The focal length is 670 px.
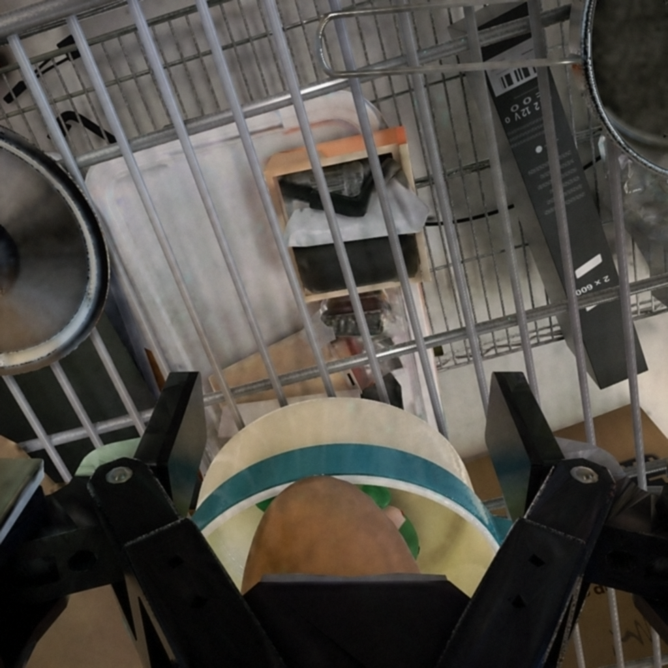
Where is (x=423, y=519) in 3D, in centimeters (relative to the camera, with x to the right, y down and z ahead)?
(4.0, 8.3, 29.9)

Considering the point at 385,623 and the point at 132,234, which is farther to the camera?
the point at 132,234

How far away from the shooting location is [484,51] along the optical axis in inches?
25.61

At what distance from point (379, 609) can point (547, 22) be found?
192 millimetres

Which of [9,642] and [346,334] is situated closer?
[9,642]

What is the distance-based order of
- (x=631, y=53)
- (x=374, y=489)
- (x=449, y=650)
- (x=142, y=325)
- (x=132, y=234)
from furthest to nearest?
(x=132, y=234)
(x=374, y=489)
(x=142, y=325)
(x=631, y=53)
(x=449, y=650)

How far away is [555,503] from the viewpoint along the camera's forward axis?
11.8 centimetres

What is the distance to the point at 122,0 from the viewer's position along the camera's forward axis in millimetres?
212

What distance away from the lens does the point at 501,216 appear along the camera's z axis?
240 millimetres

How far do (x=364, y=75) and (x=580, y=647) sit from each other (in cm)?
30.8

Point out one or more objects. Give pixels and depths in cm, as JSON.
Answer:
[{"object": "silver pot", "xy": [614, 62], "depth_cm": 21.6}]

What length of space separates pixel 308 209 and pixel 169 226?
0.159 metres

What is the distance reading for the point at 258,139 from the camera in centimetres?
63.0

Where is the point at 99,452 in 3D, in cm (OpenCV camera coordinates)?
(-4.9, 2.5, 14.1)

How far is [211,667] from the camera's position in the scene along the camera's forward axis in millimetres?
86

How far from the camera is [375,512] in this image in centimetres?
20.1

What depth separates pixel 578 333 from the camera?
262mm

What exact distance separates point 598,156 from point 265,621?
974 millimetres
